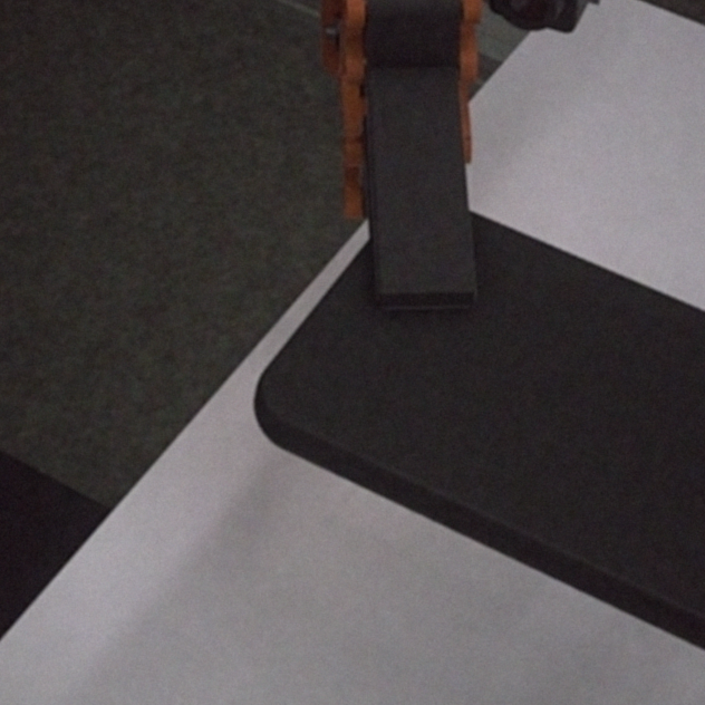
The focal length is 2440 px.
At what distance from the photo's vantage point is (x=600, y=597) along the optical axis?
507 mm

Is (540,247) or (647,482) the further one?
(540,247)

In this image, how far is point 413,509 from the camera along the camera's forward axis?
1.711 feet

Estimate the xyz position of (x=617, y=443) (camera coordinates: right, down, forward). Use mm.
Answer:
(57, 19, 524)

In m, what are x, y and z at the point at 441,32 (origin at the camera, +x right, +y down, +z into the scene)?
(0.021, -0.075, 0.573)

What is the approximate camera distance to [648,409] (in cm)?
53.0

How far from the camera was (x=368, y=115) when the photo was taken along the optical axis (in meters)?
0.574

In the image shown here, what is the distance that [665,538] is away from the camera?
508 mm

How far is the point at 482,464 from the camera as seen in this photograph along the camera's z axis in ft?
1.705

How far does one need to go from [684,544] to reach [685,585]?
10 mm

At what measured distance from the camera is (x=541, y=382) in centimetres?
53.4

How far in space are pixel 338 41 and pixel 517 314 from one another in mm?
117

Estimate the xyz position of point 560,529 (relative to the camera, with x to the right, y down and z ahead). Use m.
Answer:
(0.043, 0.037, 0.509)

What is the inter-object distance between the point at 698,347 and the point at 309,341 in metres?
0.086

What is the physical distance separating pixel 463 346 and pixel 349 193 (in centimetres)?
9.0

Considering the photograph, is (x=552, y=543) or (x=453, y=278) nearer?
(x=552, y=543)

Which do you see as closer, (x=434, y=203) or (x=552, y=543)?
(x=552, y=543)

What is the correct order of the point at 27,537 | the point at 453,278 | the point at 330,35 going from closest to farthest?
1. the point at 453,278
2. the point at 330,35
3. the point at 27,537

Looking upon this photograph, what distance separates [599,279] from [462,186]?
0.038 meters

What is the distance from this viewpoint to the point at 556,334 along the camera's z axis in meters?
0.543

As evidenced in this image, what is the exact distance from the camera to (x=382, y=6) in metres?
0.567

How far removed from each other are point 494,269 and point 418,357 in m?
0.032

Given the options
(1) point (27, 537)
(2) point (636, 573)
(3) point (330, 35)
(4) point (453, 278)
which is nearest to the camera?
(2) point (636, 573)
